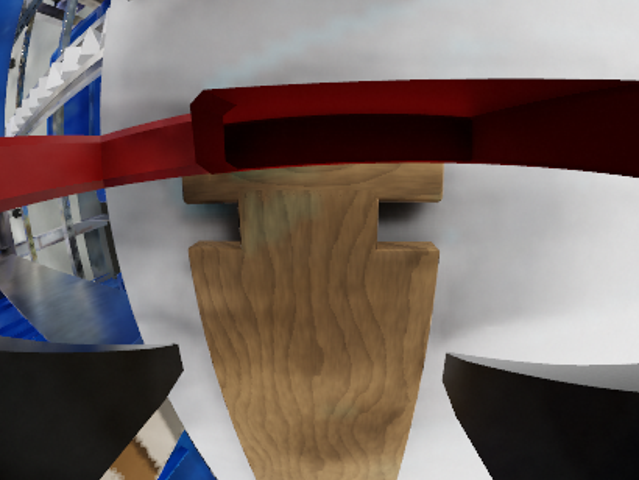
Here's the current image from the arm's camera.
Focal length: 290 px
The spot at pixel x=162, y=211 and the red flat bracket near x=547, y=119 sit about 96mm from each other.
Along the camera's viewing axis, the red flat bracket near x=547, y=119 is 15mm out.
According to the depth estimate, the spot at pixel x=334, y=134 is 28mm from the camera.
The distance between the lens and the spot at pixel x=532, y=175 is 72mm.
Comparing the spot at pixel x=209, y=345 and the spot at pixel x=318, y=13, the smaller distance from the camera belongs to the spot at pixel x=318, y=13.
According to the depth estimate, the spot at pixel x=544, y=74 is 62mm from the camera.
